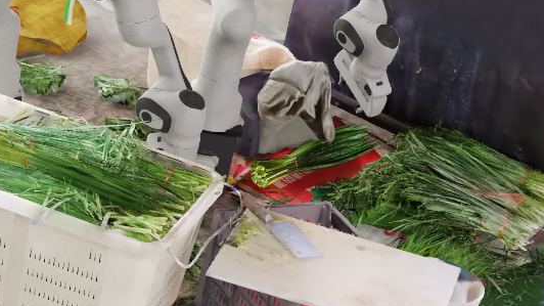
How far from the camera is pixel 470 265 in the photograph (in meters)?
4.829

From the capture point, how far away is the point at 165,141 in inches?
183.71

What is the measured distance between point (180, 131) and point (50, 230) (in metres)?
0.603

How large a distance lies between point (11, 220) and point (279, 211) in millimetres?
719

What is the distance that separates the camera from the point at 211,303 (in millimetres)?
4548

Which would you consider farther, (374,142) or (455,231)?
(374,142)

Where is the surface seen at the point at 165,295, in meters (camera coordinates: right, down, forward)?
(-0.256, 0.341, 4.396)

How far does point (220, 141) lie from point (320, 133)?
0.416 metres

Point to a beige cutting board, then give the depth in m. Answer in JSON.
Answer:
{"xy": [396, 274], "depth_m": 4.319}

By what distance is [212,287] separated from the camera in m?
4.480

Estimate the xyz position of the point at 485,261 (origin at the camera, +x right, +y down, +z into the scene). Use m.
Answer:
(0.568, 0.289, 4.883)

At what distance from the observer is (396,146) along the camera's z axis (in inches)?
206.36

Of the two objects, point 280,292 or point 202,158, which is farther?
point 202,158

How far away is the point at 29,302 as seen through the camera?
4.232 m

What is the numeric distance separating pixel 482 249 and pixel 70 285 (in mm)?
1271

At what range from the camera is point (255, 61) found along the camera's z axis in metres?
5.326

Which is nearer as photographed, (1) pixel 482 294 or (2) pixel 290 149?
(1) pixel 482 294

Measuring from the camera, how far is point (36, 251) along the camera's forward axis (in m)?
4.160
